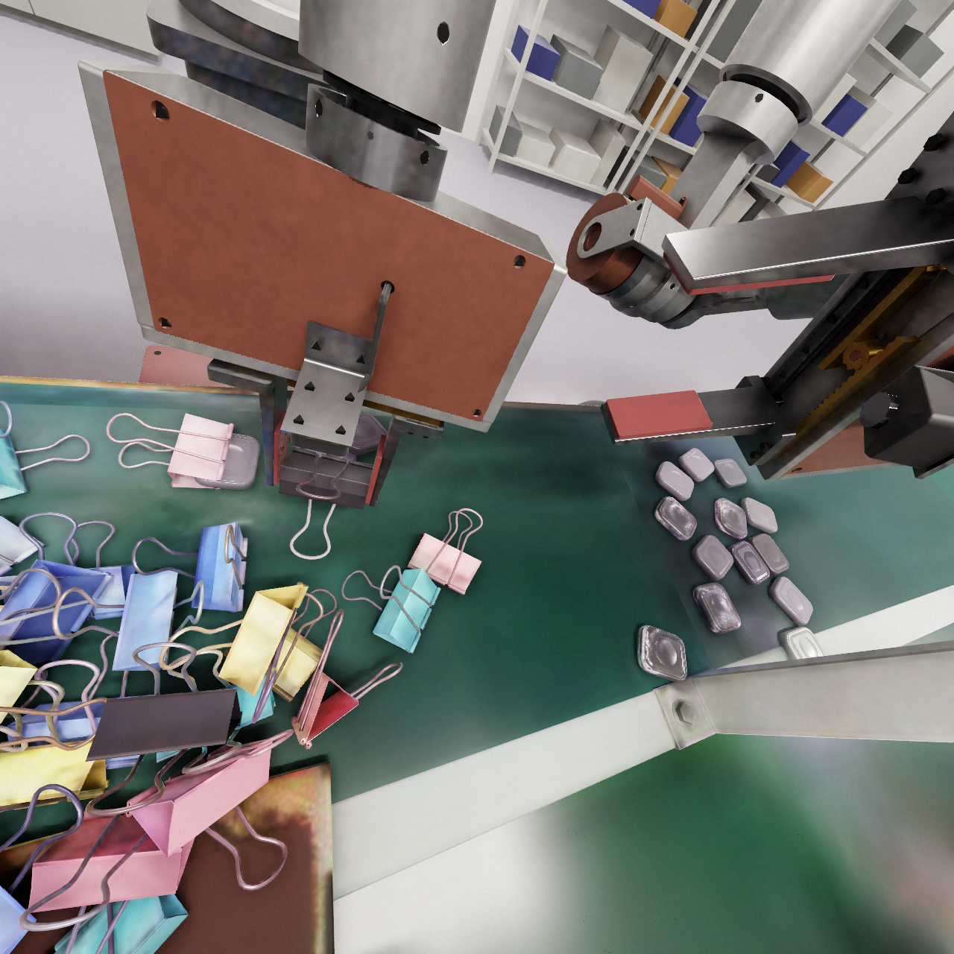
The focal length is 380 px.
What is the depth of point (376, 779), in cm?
24.1
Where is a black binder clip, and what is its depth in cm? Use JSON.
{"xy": [310, 475], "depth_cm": 23.2}
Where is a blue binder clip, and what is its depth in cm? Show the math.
Position in the image: (214, 562)
Endpoints: (132, 559), (245, 568)
Span in pixels = √((245 − 132)² + (568 − 559)²) = 113 px
Real span ≈ 6.7 cm
Distance = focal length × real span / span in pixels = 380 × 6.7 / 113 = 22.5 cm
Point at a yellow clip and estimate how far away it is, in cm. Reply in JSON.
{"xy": [246, 660], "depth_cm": 20.7}
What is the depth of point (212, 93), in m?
0.132
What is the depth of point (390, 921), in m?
0.215
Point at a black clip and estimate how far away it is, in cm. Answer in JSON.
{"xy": [172, 721], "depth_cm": 17.9}
